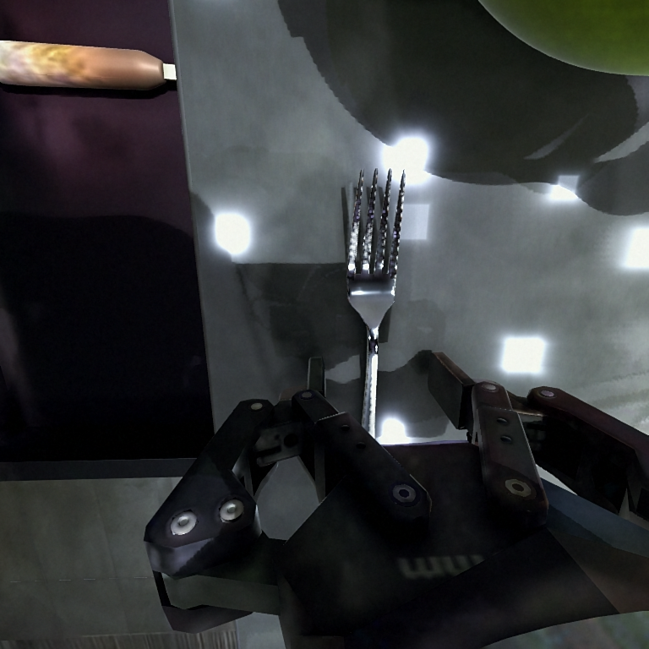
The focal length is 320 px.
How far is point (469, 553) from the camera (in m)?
0.07
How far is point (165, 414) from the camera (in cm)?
31.5
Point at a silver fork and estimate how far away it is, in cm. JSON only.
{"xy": [368, 287], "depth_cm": 16.4}
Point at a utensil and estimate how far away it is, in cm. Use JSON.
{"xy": [95, 75], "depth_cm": 21.8}
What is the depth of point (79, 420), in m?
0.31
